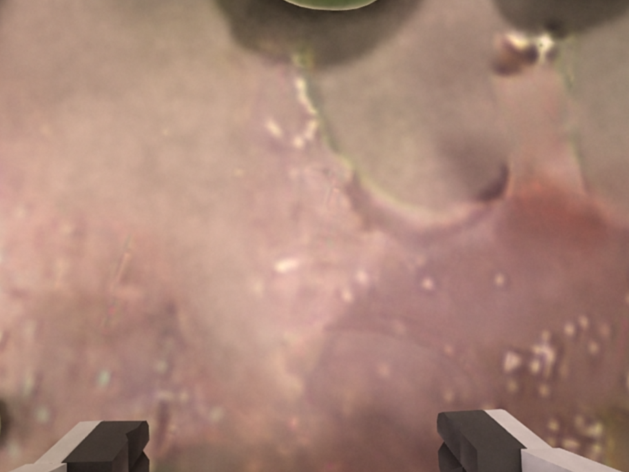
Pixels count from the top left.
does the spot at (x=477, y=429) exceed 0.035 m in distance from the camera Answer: yes
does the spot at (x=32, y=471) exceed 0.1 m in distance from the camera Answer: no
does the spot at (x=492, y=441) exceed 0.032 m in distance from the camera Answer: yes
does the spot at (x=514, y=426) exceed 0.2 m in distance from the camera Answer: no
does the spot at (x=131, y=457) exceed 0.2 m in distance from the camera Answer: no
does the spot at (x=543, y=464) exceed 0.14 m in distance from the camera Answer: no
